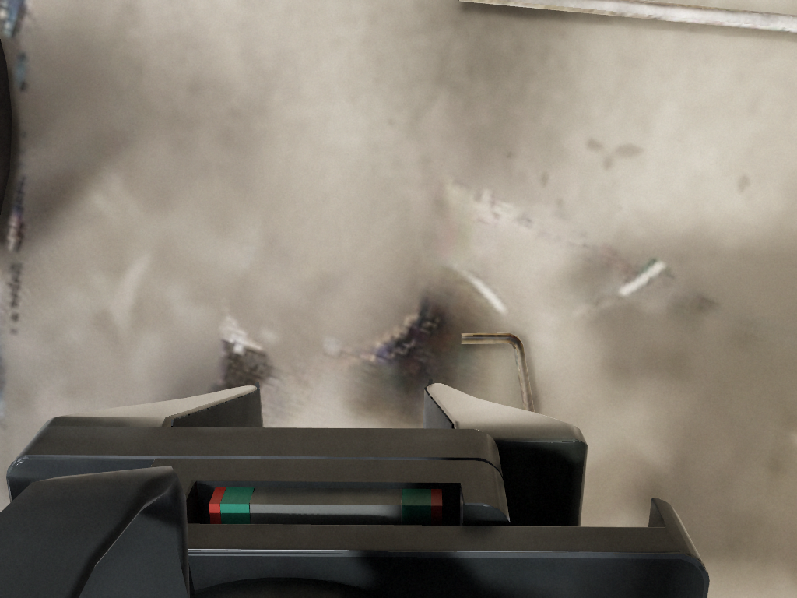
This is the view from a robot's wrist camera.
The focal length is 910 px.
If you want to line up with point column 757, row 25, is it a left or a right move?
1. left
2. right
2
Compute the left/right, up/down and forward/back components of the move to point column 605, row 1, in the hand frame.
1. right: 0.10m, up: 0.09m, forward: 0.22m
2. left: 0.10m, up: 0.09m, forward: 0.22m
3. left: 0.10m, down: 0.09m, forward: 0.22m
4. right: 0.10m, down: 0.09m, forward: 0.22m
1
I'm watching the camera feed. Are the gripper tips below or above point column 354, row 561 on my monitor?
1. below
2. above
2
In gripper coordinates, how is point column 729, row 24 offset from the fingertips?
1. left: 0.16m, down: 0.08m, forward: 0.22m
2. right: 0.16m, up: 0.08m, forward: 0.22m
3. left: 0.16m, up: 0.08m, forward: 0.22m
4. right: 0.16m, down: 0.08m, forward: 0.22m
2
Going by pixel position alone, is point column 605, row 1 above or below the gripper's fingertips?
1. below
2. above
2
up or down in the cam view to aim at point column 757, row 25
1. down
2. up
2
